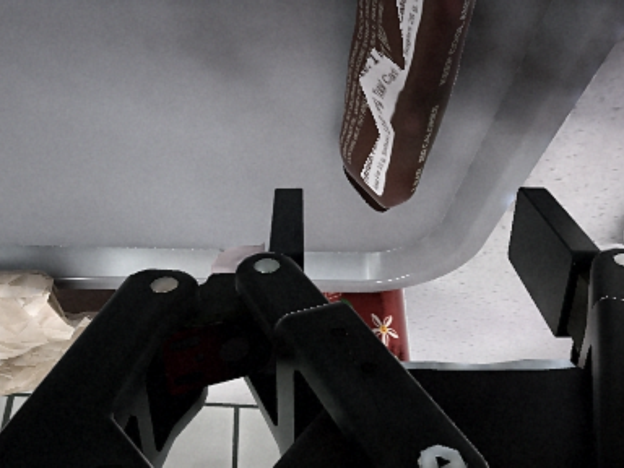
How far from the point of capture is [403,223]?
12.91 inches

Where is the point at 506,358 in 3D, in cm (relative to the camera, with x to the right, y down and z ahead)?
(16.3, 10.4, 53.0)

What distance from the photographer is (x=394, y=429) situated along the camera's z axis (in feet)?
0.253

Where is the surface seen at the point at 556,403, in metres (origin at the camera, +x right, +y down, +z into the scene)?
(0.035, 0.025, 0.091)

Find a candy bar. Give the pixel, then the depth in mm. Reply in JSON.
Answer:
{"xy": [387, 161], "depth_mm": 230}

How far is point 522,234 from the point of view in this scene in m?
0.159

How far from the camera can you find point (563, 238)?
0.136 m

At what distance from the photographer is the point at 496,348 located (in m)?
0.508

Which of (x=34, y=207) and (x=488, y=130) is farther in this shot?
(x=34, y=207)

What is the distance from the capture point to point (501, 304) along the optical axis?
432 mm

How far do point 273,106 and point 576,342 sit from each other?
0.155 m

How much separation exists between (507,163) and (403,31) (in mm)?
99

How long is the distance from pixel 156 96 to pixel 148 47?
0.97 inches

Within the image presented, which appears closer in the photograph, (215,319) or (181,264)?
(215,319)

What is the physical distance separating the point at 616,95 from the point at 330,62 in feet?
0.388

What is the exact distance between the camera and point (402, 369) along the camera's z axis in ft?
0.286

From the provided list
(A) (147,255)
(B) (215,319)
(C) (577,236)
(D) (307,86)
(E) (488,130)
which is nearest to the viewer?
(B) (215,319)

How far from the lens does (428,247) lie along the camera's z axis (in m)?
0.341
